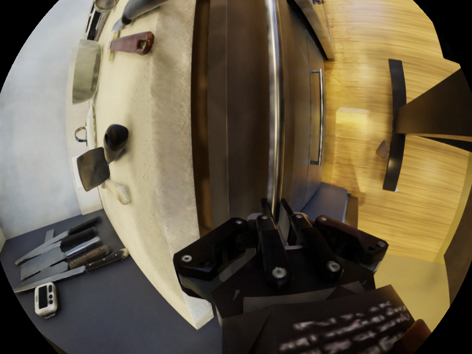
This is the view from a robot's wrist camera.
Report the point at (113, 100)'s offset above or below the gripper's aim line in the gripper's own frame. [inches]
5.0 inches up

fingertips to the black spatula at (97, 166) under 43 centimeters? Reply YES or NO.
YES

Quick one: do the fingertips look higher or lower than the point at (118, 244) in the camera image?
higher

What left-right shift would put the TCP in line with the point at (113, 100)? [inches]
8.0 inches to the left

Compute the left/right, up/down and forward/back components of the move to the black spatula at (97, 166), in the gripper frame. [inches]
12.1 inches to the left; 0.9 inches up; 3.8 inches forward

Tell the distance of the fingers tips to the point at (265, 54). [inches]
6.6 inches

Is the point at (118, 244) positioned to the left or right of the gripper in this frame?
left

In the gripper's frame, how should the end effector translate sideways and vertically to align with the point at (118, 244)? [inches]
14.5 inches to the left; 8.2 inches down

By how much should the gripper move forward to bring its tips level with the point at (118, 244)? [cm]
14.9 centimeters

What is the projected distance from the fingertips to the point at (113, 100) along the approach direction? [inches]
1.6 inches

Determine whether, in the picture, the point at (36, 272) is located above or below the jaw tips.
below

